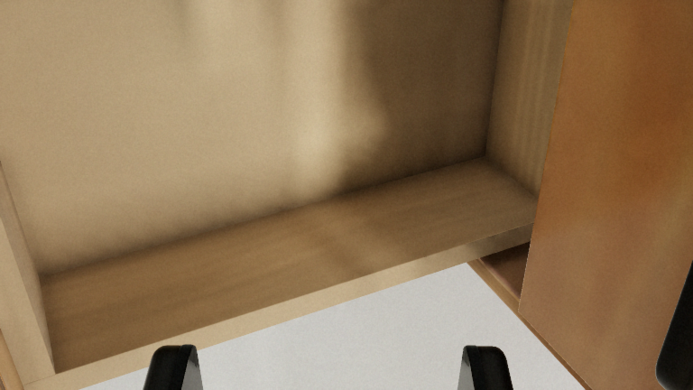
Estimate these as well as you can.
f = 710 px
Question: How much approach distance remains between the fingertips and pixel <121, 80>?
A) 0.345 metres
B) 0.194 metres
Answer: B

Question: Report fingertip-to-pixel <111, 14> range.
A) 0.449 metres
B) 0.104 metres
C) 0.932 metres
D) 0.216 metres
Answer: D

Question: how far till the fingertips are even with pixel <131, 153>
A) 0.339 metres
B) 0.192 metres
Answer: B

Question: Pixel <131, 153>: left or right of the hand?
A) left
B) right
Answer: A

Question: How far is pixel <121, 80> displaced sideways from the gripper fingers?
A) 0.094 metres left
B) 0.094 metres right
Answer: A

